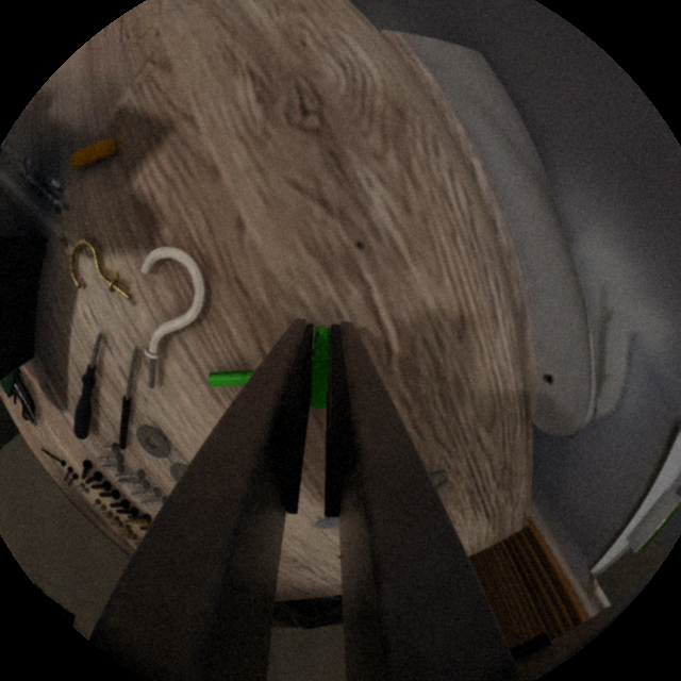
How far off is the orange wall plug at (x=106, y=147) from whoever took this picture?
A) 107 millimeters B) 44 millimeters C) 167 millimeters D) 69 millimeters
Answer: D)
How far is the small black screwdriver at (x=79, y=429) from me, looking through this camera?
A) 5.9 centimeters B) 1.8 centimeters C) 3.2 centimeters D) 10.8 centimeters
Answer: D)
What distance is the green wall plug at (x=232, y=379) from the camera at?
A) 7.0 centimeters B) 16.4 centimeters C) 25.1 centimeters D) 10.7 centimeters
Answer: D)
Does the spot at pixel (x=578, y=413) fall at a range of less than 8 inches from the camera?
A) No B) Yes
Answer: B)
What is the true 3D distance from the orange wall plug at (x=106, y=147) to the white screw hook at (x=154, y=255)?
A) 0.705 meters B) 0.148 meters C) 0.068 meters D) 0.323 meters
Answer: C)
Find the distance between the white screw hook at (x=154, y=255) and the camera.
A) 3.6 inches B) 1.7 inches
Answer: A)
